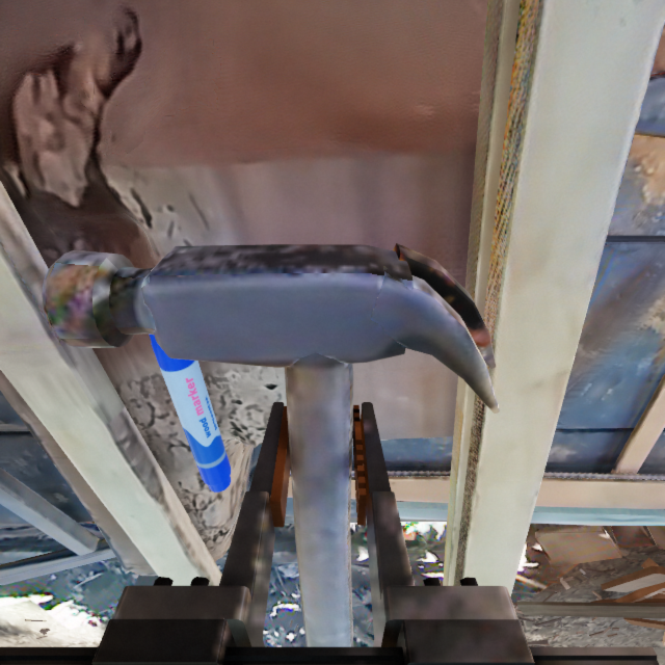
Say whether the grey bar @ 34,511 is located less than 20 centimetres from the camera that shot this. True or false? False.
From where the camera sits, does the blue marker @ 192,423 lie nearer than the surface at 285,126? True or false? False.
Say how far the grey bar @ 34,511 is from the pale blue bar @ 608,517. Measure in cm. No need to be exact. 76 centimetres.
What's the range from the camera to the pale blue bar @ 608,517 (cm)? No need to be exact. 51 centimetres.
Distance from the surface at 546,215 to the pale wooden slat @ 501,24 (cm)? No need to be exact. 6 centimetres.
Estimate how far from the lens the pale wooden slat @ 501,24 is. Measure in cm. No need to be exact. 12 centimetres.
